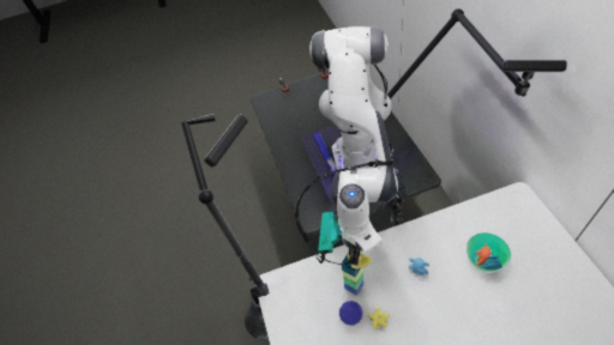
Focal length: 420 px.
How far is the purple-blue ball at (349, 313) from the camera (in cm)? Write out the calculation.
Actual span ≈ 8.2 cm
Opposite edges: (342, 321), (359, 304)
Apparent span = √((359 - 342)² + (321 - 304)²) = 24 px
Distance from the camera = focal length · actual span / apparent span = 420 · 8.2 / 24 = 143.5 cm
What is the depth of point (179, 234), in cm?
274.0
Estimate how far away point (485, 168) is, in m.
2.077
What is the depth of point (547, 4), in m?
1.345
